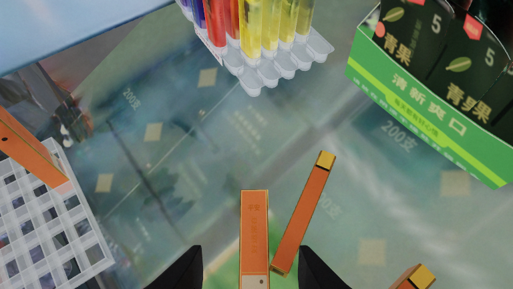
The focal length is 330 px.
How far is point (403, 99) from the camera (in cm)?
23.7
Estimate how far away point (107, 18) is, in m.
0.290
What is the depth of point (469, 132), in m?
0.209
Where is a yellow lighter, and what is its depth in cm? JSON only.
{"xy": [246, 14], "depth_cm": 23.9}
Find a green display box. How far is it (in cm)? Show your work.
Position in the image: (401, 86)
Edges: (356, 31), (499, 187)
Apparent span = sqrt((499 - 356)^2 + (187 - 31)^2) = 212 px
Real span ≈ 14.3 cm
Depth = focal length * real span / apparent span = 330 * 14.3 / 212 = 22.3 cm
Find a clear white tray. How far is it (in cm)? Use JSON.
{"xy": [18, 248], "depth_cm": 19.5}
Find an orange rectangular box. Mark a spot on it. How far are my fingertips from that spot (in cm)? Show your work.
Where the fingertips would meet: pixel (250, 258), depth ≈ 12.1 cm
Orange rectangular box: pixel (257, 215), depth ≈ 20.4 cm
Forward = object depth - fingertip depth = 20.4 - 12.1 = 8.3 cm
Right of the fingertips ≈ 0.3 cm
Down from the fingertips ≈ 0.2 cm
Straight-line distance = sqrt(forward^2 + right^2 + down^2) = sqrt(8.3^2 + 0.3^2 + 0.2^2) = 8.3 cm
